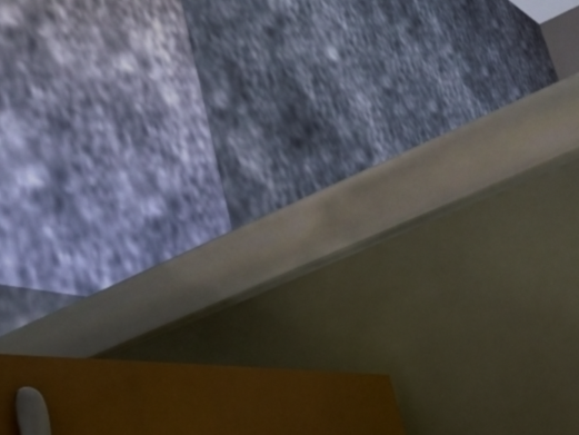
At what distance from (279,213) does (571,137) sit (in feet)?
0.614

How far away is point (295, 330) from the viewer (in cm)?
71.8

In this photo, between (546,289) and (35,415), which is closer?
(35,415)

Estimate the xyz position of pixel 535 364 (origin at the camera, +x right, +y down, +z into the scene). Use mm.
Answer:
(131, 78, 633)

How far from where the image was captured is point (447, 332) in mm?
663

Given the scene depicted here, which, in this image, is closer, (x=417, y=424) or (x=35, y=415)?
(x=35, y=415)

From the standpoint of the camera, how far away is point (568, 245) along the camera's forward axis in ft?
2.071

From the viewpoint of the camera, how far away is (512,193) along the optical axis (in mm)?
653

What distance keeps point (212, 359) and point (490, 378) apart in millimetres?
187

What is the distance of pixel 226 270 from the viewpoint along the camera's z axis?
2.399 feet

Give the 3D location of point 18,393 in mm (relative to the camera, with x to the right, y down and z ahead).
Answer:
(-90, 58, 405)

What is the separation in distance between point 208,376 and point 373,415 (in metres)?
0.140

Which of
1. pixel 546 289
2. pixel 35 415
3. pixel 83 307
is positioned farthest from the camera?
pixel 83 307

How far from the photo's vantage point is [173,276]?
2.471 feet

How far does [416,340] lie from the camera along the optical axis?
0.673m

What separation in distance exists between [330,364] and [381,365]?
34 millimetres

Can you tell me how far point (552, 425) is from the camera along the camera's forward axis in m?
0.623
